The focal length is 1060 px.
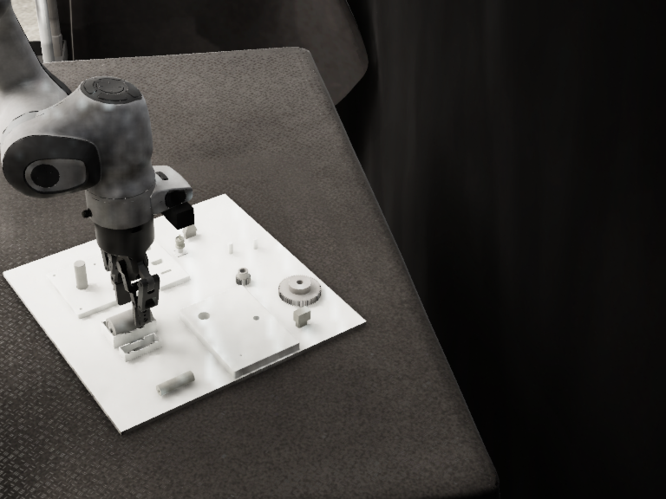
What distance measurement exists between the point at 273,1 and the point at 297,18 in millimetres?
77

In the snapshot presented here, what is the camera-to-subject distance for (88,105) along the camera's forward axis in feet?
3.949

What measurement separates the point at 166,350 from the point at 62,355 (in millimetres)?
139

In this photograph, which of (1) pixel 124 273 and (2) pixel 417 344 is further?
(2) pixel 417 344

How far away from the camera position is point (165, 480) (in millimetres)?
1254

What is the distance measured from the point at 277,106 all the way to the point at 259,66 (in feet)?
0.548

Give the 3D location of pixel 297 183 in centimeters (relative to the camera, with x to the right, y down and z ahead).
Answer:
(-6.1, -11.2, 178.1)

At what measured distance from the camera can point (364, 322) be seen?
4.893 ft

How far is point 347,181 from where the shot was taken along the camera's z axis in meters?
1.790

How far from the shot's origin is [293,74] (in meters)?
2.092

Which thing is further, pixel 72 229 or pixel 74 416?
pixel 72 229

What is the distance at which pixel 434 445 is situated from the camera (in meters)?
1.316

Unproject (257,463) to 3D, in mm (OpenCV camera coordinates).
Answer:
(-92, 259, 1282)

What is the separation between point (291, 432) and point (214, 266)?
1.149 feet

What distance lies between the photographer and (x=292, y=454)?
129.5cm

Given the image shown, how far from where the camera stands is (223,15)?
282.1cm

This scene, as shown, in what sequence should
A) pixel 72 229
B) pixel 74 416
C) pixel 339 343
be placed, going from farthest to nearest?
pixel 72 229, pixel 339 343, pixel 74 416
